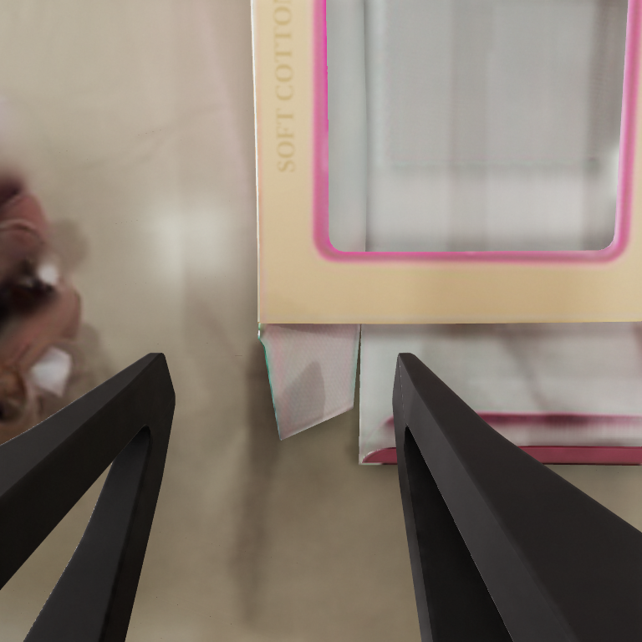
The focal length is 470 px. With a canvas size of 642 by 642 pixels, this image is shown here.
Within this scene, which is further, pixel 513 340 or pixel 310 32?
pixel 513 340

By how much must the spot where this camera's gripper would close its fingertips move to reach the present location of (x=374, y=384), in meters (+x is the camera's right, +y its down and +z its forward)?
(0.024, 0.008, 0.041)

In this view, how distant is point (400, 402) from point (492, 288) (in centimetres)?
3.2

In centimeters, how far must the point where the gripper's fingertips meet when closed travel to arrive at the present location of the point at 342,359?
3.7

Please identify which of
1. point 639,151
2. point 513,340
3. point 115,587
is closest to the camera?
point 115,587

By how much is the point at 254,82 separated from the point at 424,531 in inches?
3.62

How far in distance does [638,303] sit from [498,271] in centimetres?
3.1

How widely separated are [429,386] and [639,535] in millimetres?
37

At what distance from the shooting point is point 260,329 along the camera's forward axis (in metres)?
0.101

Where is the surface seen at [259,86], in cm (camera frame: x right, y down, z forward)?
(-1.3, -4.8, 9.6)

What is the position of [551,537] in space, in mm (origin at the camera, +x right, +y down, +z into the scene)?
(21, 20, 43)

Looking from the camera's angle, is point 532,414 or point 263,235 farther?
point 532,414

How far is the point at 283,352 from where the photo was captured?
109 mm

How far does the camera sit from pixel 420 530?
0.080 metres

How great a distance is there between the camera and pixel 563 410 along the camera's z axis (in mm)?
140

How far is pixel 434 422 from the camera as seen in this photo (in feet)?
0.219

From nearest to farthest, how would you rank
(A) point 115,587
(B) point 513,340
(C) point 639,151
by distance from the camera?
(A) point 115,587
(C) point 639,151
(B) point 513,340

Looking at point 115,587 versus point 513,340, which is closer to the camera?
point 115,587

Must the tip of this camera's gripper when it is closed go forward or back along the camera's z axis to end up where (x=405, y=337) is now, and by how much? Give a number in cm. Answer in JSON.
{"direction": "forward", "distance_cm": 4.0}

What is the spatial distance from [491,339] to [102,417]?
0.357ft

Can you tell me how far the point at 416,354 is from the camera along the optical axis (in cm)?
13.9

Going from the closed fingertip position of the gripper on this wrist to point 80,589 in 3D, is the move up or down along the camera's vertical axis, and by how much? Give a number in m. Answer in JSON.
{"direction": "down", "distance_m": 0.032}

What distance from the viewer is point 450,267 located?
0.099 m

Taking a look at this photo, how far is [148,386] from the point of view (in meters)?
0.086

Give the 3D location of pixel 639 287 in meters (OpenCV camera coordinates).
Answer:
(0.068, -0.007, 0.099)

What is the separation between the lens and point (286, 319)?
0.100m

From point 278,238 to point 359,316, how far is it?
0.024 meters
